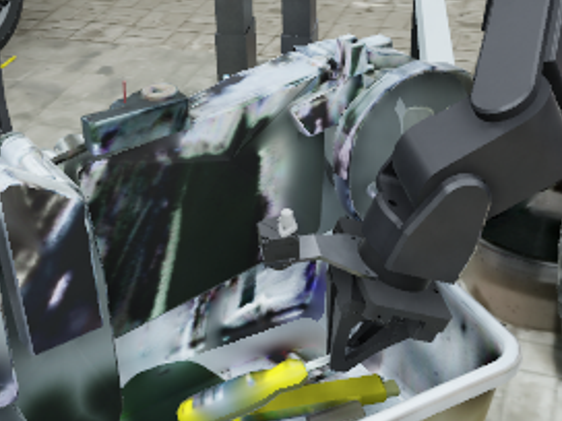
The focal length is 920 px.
How far into the scene is the grey metal gearbox housing at 125,230, counting from the camera in centimetres? Round it. Answer: approx. 66 cm
How far does the yellow handled screwdriver at 248,397 lie from the point of view of this shot in centimetres? Round it. Answer: approx. 69 cm
How far does the camera sit from the point at 368,397 in centimetres? Round it. Answer: approx. 76 cm
